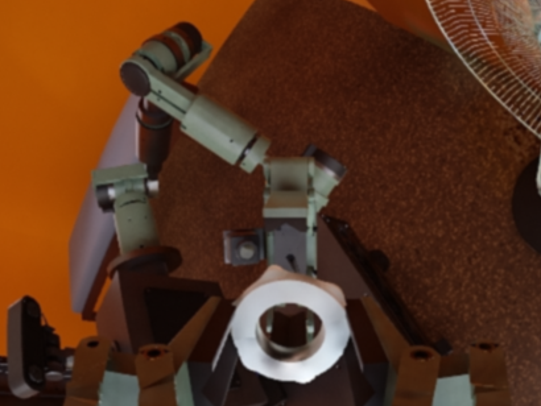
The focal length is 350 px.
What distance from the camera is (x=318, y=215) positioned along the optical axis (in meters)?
0.896

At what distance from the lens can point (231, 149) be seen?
1.513 feet

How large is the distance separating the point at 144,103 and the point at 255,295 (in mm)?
536

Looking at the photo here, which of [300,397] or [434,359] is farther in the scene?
[300,397]

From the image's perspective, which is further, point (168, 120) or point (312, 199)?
point (168, 120)

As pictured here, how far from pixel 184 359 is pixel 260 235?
20.3 cm

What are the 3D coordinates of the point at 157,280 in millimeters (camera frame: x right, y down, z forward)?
(-210, 142, 613)

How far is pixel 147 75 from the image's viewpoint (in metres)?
0.444

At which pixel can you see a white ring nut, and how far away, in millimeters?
(330, 336), 127 millimeters

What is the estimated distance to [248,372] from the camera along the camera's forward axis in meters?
0.570

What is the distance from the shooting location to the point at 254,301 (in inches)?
5.03

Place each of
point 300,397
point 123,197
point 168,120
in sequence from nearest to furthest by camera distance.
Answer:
point 168,120 → point 123,197 → point 300,397

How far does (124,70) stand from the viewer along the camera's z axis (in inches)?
17.69

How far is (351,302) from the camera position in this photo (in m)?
0.131

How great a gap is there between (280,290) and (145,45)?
46.3cm

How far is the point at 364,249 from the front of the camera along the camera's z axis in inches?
35.66

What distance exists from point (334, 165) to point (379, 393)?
1.315 feet

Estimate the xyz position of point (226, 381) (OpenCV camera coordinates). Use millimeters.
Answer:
(-16, 60, 107)
